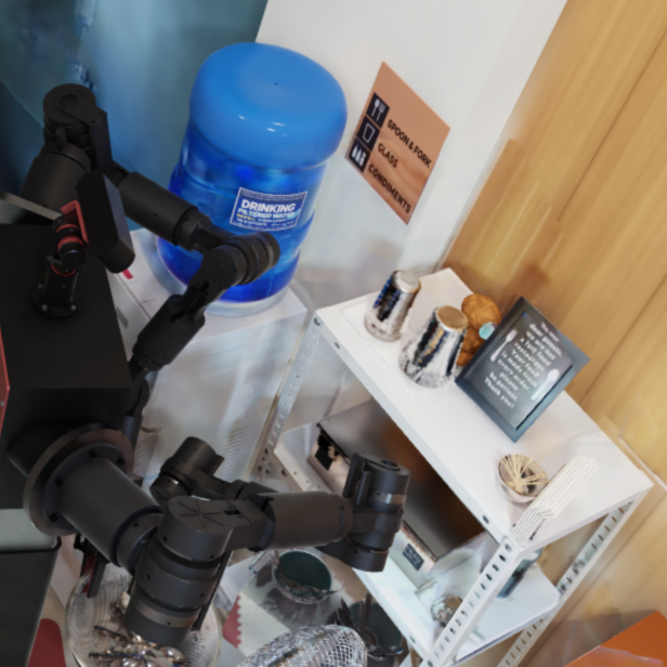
Estimate how far from the lens the black framed sign is.
Roughly 193 centimeters.
Is the black framed sign's width under 10 centimeters?
No.
Find the distance between the white napkins at (579, 470) and the camera.
Roughly 181 centimeters.
